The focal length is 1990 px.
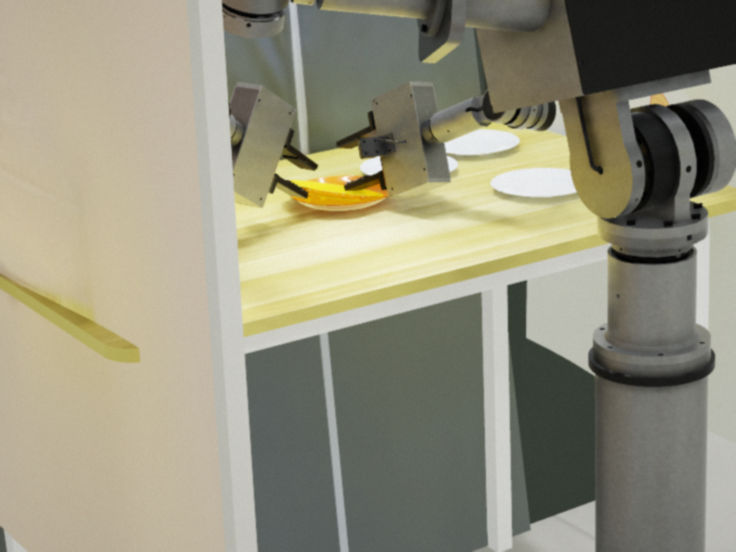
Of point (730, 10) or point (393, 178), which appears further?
point (393, 178)

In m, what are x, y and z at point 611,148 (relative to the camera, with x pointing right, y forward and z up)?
(0.265, 2.160, 0.139)

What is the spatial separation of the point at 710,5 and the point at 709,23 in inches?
0.79

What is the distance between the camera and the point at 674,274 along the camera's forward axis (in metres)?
2.218

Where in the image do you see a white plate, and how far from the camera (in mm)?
[540,180], 2857 mm

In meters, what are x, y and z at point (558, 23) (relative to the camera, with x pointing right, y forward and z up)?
(0.199, 2.083, 0.264)

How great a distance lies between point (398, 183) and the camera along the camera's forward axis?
8.943ft

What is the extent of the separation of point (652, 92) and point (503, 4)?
20.1 centimetres

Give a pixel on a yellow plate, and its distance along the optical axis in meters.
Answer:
(325, 193), 2.723 meters

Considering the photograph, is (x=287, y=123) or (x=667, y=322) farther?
(x=287, y=123)

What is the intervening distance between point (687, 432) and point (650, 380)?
0.087m

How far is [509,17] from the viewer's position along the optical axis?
6.867ft

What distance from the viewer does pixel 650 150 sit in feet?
7.070

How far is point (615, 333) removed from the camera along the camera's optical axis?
89.16 inches

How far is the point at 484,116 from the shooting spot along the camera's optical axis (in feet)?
8.592

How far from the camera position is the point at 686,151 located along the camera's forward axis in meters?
2.173

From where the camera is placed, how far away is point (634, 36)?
2108mm

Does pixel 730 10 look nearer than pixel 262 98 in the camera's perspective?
Yes

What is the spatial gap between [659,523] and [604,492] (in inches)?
2.93
